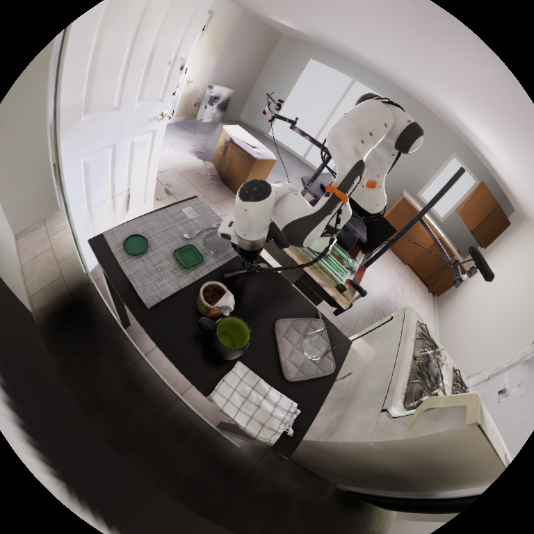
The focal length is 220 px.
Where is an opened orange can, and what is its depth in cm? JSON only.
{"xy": [222, 306], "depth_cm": 55.0}
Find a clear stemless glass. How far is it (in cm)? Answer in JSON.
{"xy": [325, 338], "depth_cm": 64.3}
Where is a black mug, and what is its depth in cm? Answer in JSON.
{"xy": [229, 332], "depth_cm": 57.7}
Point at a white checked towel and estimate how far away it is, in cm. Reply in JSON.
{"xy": [243, 407], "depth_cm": 46.3}
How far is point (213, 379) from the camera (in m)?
0.49
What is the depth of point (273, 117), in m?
0.68
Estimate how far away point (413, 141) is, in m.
0.39
